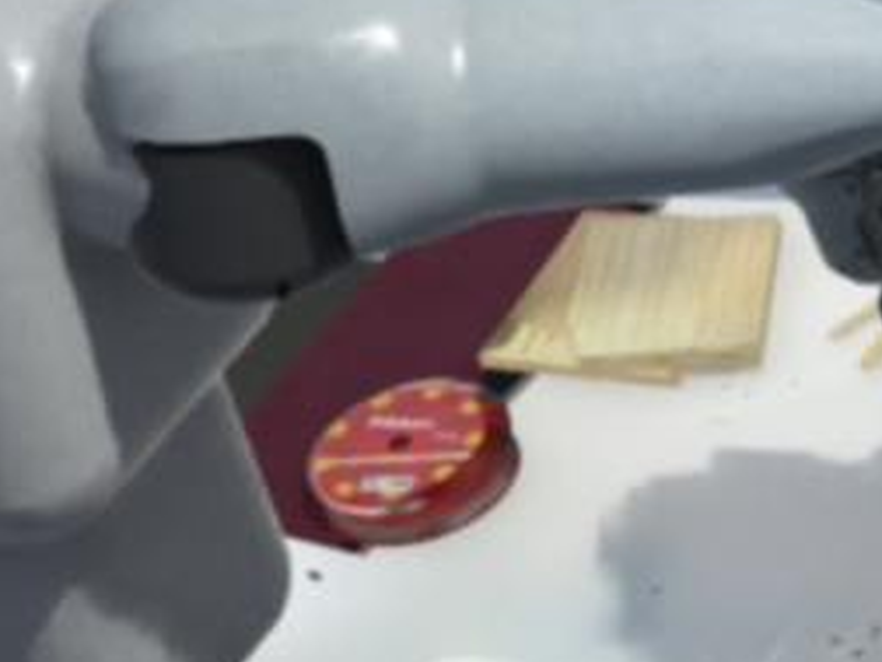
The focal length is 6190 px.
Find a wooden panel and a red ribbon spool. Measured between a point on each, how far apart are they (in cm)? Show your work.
Wooden panel: at (694, 302), depth ≈ 323.2 cm
Red ribbon spool: at (435, 467), depth ≈ 316.2 cm
Difference across the image ≈ 15.5 cm
Depth difference = 323.2 − 316.2 = 7.0 cm
Straight-line distance = √(difference across the image² + depth difference²) = √(15.5² + 7.0²) = 17.0 cm
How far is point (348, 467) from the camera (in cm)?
318.0
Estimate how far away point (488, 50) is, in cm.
231.8
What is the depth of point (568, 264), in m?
3.307
